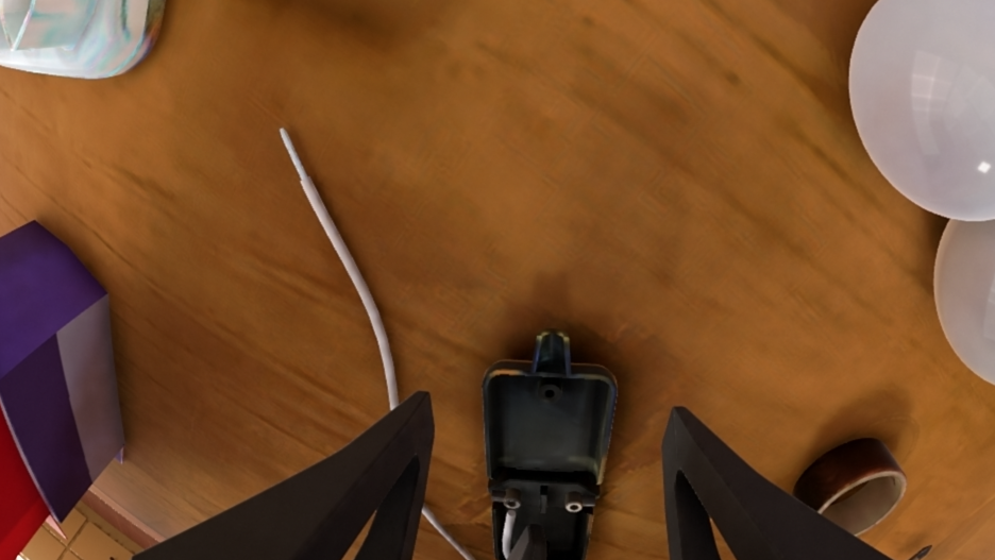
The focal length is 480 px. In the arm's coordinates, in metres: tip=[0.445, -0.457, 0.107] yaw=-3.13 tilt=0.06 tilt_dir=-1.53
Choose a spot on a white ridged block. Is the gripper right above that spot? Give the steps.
White ridged block: at (99, 15)
Spot straight below the gripper: (552, 372)
Error right in the picture ≈ -0.122 m
Error up in the picture ≈ 0.098 m
Picture right, in the arm's axes = (cos(yaw), sin(yaw)) = (cos(-3.13), sin(-3.13)) = (-1.000, -0.012)
Picture up, in the arm's axes = (-sin(yaw), cos(yaw)) = (0.012, -1.000)
Move = error right * picture right + error up * picture up = -0.122 * (-1.000, -0.012) + 0.098 * (0.012, -1.000) = (0.123, -0.097) m
Goal = tip + move = (0.445, -0.457) + (0.123, -0.097) = (0.568, -0.554) m
Distance to move = sqrt(0.123^2 + (-0.097)^2) = 0.157 m
Lined up (within 0.02 m)? 0.157 >= 0.02, so no
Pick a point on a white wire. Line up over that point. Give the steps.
White wire: at (352, 267)
Spot straight below the gripper: (552, 372)
Error right in the picture ≈ -0.053 m
Error up in the picture ≈ 0.027 m
Picture right, in the arm's axes = (cos(yaw), sin(yaw)) = (cos(-3.13), sin(-3.13)) = (-1.000, -0.012)
Picture up, in the arm's axes = (-sin(yaw), cos(yaw)) = (0.012, -1.000)
Move = error right * picture right + error up * picture up = -0.053 * (-1.000, -0.012) + 0.027 * (0.012, -1.000) = (0.053, -0.026) m
Goal = tip + move = (0.445, -0.457) + (0.053, -0.026) = (0.498, -0.483) m
Distance to move = sqrt(0.053^2 + (-0.026)^2) = 0.059 m
Lined up before moving (within 0.02 m)? 0.059 >= 0.02, so no
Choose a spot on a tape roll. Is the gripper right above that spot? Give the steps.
Tape roll: at (870, 505)
Spot straight below the gripper: (552, 372)
Error right in the picture ≈ 0.129 m
Error up in the picture ≈ -0.063 m
Picture right, in the arm's axes = (cos(yaw), sin(yaw)) = (cos(-3.13), sin(-3.13)) = (-1.000, -0.012)
Picture up, in the arm's axes = (-sin(yaw), cos(yaw)) = (0.012, -1.000)
Move = error right * picture right + error up * picture up = 0.129 * (-1.000, -0.012) + (-0.063) * (0.012, -1.000) = (-0.130, 0.061) m
Goal = tip + move = (0.445, -0.457) + (-0.130, 0.061) = (0.315, -0.396) m
Distance to move = sqrt((-0.130)^2 + 0.061^2) = 0.144 m
Lined up (within 0.02 m)? 0.144 >= 0.02, so no
